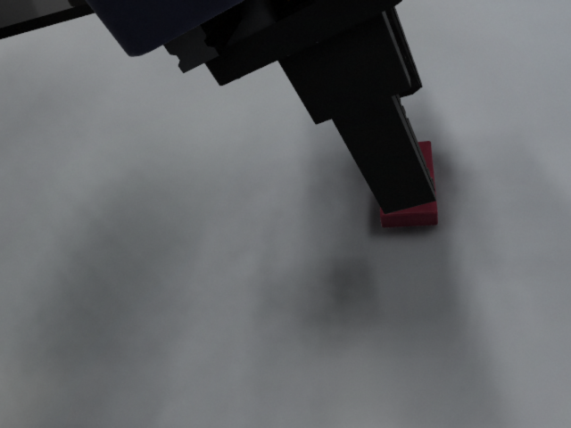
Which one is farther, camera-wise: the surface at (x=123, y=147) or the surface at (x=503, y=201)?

surface at (x=123, y=147)

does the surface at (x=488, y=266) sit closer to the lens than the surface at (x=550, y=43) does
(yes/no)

Yes

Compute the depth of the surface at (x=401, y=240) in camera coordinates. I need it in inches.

6

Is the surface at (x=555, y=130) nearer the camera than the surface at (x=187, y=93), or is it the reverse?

surface at (x=555, y=130)

